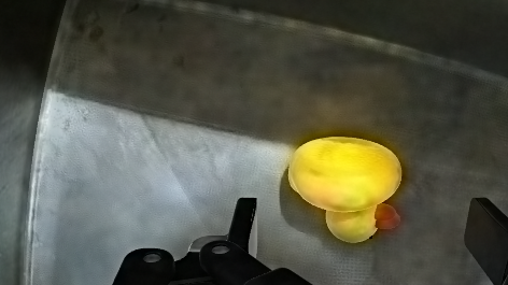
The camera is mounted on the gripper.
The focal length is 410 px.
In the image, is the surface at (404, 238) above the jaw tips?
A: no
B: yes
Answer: A
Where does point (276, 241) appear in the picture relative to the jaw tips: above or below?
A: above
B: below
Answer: B
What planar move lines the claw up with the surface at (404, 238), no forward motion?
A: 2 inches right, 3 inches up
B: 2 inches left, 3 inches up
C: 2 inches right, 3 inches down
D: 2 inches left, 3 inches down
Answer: C
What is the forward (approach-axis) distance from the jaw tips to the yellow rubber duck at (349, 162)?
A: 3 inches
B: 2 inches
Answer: A
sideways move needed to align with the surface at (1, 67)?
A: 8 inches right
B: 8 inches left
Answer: B
